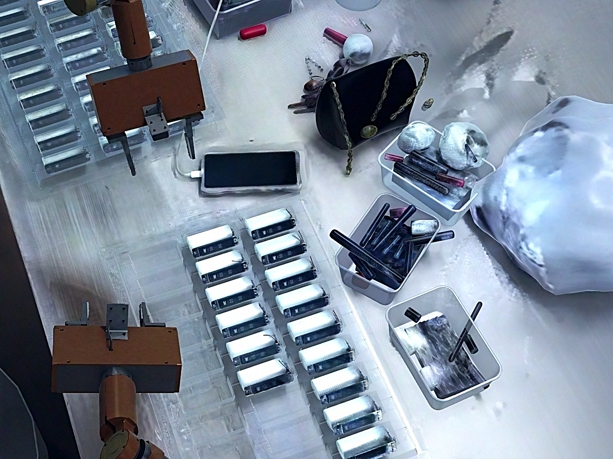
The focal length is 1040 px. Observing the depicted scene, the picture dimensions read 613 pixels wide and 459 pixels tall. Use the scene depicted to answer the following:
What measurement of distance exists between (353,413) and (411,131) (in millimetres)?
482

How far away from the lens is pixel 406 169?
164.8 centimetres

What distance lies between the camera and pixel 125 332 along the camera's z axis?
1317mm

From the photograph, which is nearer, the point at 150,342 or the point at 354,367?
the point at 150,342

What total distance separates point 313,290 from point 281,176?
8.90 inches

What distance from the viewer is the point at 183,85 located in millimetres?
1507

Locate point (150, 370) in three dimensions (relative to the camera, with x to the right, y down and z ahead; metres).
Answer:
(-0.192, 0.173, 1.272)

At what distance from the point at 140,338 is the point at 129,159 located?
1.119ft

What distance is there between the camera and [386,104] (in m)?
1.681

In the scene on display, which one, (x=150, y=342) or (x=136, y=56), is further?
(x=136, y=56)

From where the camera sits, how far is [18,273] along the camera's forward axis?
2.440 metres

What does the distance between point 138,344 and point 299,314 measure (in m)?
0.303

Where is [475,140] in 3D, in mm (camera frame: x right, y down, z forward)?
(269, -142, 1655)

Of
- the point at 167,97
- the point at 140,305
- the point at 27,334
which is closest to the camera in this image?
the point at 140,305

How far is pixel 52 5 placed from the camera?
1.797 meters

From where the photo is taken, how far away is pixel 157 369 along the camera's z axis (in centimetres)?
127.3

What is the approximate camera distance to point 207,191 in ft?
5.458
